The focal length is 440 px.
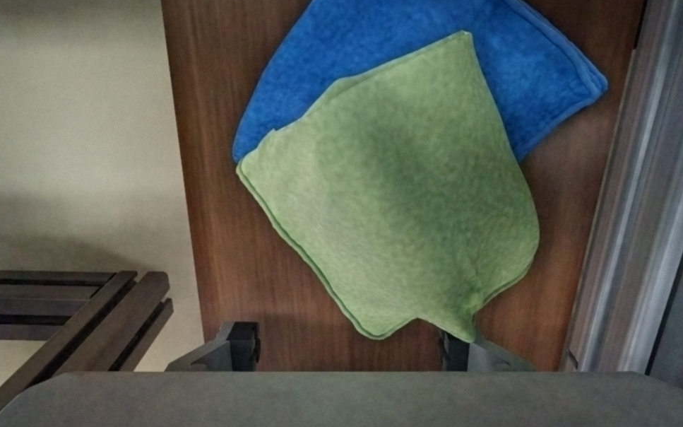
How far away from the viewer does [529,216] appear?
0.163 m

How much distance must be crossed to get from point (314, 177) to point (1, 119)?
294mm

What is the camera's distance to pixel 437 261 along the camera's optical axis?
14.1 cm

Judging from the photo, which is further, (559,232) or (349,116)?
(559,232)

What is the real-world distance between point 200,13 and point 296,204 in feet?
0.256

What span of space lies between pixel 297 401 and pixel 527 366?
8.2cm

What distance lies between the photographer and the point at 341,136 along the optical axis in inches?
4.89

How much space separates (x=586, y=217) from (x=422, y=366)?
0.100 metres

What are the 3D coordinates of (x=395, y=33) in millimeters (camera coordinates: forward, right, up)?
(150, 18, 61)

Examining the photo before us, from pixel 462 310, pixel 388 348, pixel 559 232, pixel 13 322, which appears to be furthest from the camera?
pixel 13 322

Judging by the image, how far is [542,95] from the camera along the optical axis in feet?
0.508

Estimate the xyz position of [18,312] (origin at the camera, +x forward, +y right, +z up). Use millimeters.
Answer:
(319, -232, -71)

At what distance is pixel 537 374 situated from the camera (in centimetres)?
13.8

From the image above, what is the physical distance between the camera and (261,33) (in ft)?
0.532

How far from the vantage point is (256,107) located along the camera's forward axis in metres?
0.159

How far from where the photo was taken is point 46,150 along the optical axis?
0.318m

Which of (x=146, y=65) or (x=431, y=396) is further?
(x=146, y=65)
